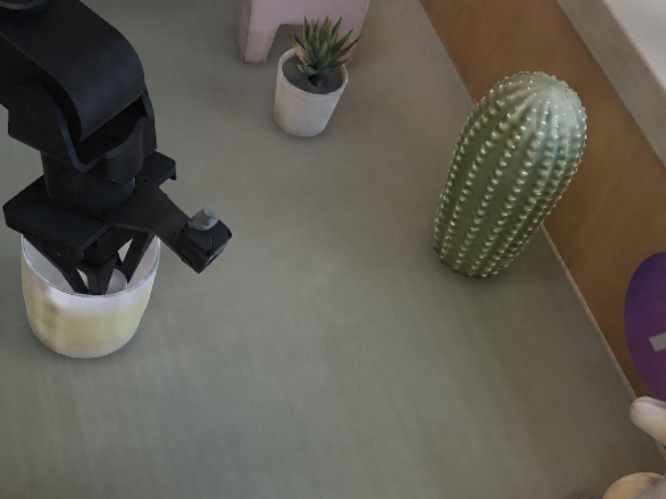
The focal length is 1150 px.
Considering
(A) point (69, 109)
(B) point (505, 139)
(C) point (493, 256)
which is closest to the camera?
(A) point (69, 109)

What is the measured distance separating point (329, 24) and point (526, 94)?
199 millimetres

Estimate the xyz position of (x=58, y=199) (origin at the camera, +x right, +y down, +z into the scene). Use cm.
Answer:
(-17.3, -3.2, 71.7)

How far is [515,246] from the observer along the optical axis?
0.908 meters

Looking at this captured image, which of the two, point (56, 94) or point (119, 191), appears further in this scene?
point (119, 191)

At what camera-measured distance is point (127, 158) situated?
0.699m

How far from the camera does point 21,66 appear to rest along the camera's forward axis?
65.4cm

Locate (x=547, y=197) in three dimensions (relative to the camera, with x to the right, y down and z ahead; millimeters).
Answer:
(159, -38, 857)

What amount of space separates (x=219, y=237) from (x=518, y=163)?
0.816 feet

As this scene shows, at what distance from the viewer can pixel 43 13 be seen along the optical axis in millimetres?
667

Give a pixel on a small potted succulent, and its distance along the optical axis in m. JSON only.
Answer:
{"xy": [307, 106], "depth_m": 0.967}

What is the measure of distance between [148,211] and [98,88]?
93mm

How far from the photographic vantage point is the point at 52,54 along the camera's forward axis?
65.2cm

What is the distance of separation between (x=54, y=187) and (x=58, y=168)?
1.9cm

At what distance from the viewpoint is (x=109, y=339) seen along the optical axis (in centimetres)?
79.7

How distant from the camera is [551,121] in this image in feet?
2.680

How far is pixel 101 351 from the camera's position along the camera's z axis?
810mm

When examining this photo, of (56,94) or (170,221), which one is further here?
(170,221)
